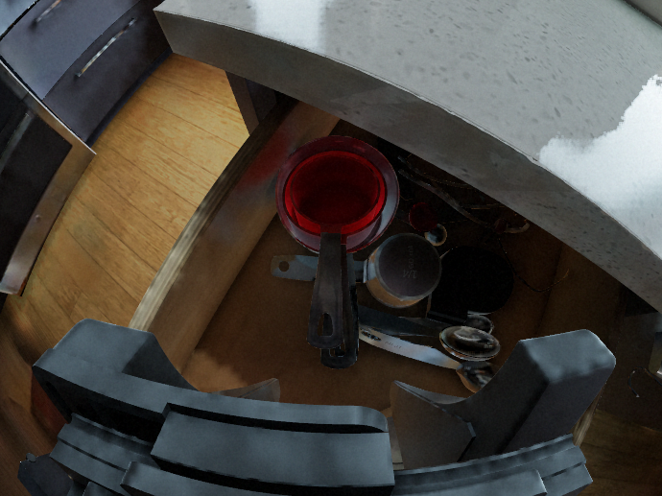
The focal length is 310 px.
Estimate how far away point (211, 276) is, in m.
0.187
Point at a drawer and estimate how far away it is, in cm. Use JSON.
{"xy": [122, 66], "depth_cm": 100.1}
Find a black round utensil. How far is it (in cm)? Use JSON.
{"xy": [490, 273], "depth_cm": 22.1}
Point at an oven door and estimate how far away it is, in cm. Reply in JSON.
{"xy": [16, 186], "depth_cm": 69.1}
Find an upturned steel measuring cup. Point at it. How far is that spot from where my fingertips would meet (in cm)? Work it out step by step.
Where the fingertips would meet: at (335, 387), depth ≈ 14.2 cm
Upturned steel measuring cup: at (412, 257), depth ≈ 20.6 cm
Ahead = object depth - fingertip depth = 20.6 - 14.2 = 6.4 cm
Right of the fingertips ≈ 5.0 cm
Down from the fingertips ≈ -5.9 cm
Total distance = √(ahead² + right² + down²) = √(6.4² + 5.0² + (-5.9)²) = 10.0 cm
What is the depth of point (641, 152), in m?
0.104
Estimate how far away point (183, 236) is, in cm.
15.1
